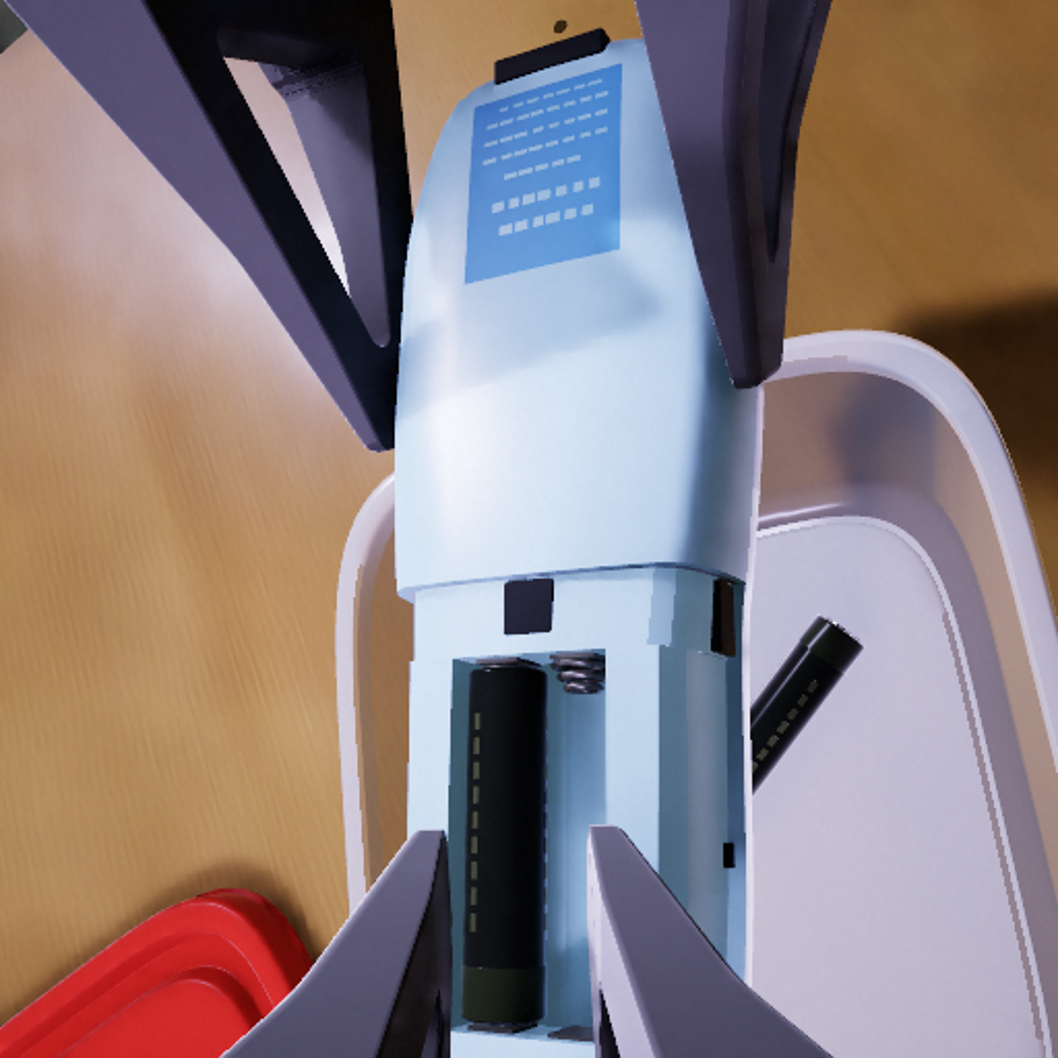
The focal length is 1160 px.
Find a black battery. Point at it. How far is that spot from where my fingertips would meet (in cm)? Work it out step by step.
Where the fingertips would meet: pixel (518, 877), depth ≈ 11.4 cm
Black battery: pixel (494, 819), depth ≈ 14.2 cm
Ahead = object depth − fingertip depth = 14.2 − 11.4 = 2.8 cm
Right of the fingertips ≈ -0.3 cm
Down from the fingertips ≈ 0.1 cm
Total distance = √(ahead² + right² + down²) = √(2.8² + (-0.3)² + 0.1²) = 2.8 cm
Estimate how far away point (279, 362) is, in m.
0.297
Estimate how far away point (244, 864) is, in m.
0.266
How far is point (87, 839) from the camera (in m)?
0.289
